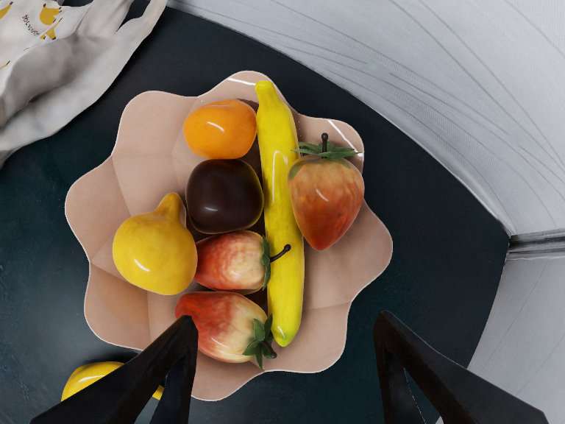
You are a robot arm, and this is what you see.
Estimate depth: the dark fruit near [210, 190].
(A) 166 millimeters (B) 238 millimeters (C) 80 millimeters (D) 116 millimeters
A
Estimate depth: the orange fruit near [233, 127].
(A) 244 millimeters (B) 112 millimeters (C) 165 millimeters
C
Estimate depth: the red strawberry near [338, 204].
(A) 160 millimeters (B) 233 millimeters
A
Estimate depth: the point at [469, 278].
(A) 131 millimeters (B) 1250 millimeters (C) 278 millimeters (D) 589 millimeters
C
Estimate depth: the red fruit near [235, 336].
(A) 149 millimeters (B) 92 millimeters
A
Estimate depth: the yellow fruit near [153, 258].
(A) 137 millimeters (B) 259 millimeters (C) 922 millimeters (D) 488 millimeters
A
